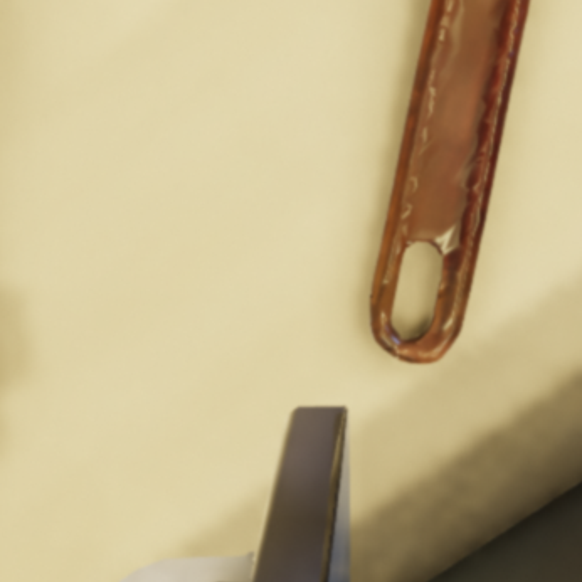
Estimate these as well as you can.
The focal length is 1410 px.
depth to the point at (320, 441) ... 14 centimetres
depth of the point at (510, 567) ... 31 centimetres
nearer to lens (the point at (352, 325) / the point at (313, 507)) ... The point at (313, 507)
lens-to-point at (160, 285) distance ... 31 centimetres
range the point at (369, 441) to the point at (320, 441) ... 18 centimetres
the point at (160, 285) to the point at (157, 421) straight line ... 3 centimetres
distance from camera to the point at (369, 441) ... 32 centimetres
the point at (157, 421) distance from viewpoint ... 33 centimetres
